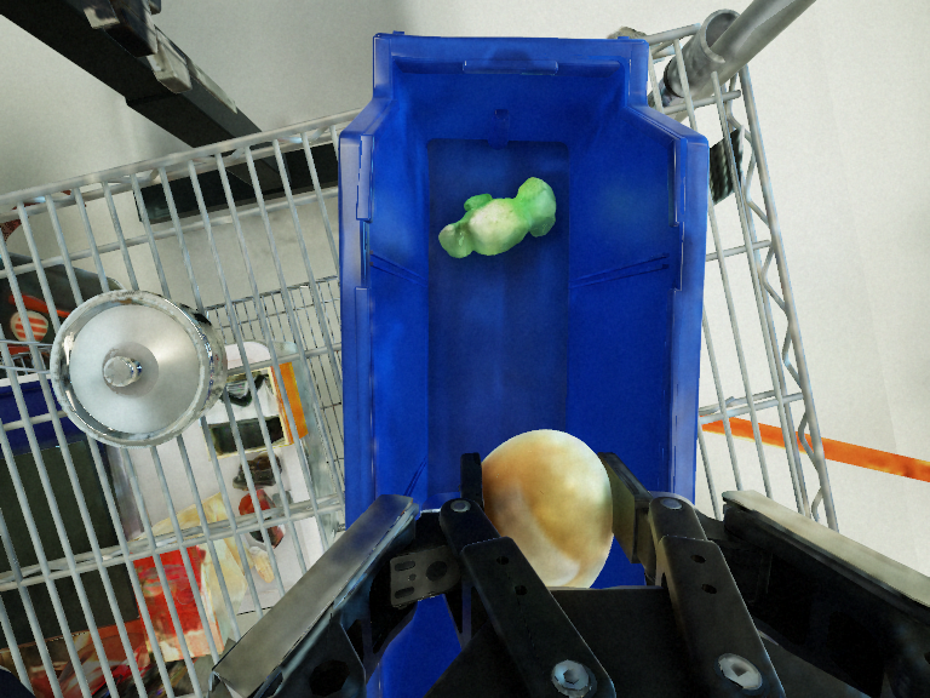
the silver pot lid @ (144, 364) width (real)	10.0 cm
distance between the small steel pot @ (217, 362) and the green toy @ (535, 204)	22.8 cm
